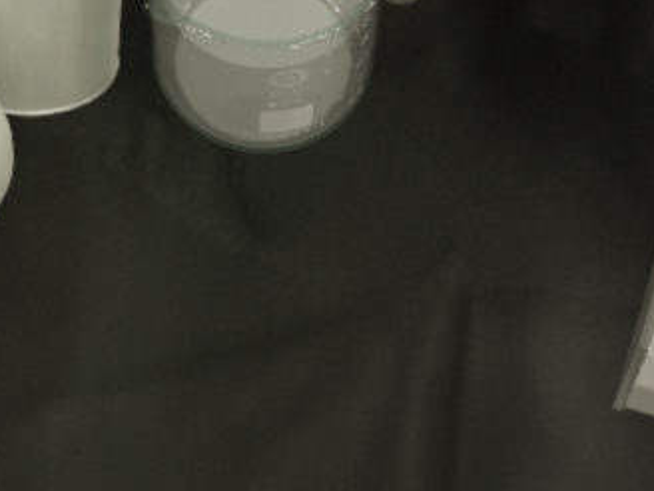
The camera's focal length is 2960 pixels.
**Question:** Depth reading at the point at (415,148) in centimeters?
**Answer:** The depth is 114.0 centimeters.

**Question:** Could you tell me how far apart the point at (162,200) and the point at (377,490) really are in centimeters?
**Answer:** Just about 13.9 centimeters.

**Question:** Depth of the point at (395,434) from the viewer in centimeters?
**Answer:** Somewhere near 110.0 centimeters.

**Question:** Could you estimate how far the point at (377,490) is from the camera in centimeters?
**Answer:** Roughly 109.2 centimeters from the viewpoint.

**Question:** Tell me if the point at (166,316) is nearer to the camera than 53 centimeters.
**Answer:** no

